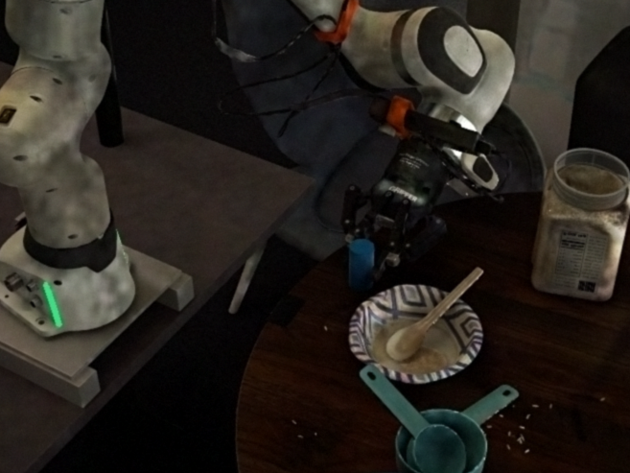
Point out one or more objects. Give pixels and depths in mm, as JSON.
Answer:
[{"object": "cream spoon", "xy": [397, 349], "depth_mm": 1319}, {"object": "blue cylinder block", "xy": [356, 264], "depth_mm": 1375}, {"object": "small measuring cup", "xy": [429, 439], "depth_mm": 1201}]

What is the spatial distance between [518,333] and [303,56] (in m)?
1.584

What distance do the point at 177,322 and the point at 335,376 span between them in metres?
0.490

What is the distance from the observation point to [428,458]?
1.195 metres

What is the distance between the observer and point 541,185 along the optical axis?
8.648ft

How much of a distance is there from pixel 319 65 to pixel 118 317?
1309 mm

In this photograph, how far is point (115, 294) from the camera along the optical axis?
5.361 feet

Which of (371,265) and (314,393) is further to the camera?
(371,265)

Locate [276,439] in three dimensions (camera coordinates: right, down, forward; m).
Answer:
(-0.041, 0.215, 1.233)

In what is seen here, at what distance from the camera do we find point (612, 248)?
1.327 m

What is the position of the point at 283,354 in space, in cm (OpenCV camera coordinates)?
(-3.6, 13.4, 132.6)

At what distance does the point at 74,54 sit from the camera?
1352mm

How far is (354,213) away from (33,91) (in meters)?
0.412

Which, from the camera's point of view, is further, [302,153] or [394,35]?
[302,153]

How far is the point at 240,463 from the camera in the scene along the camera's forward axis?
120.9 centimetres

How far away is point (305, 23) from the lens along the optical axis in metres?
2.843

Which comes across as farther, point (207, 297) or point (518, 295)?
point (207, 297)

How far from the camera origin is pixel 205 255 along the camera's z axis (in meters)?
1.833
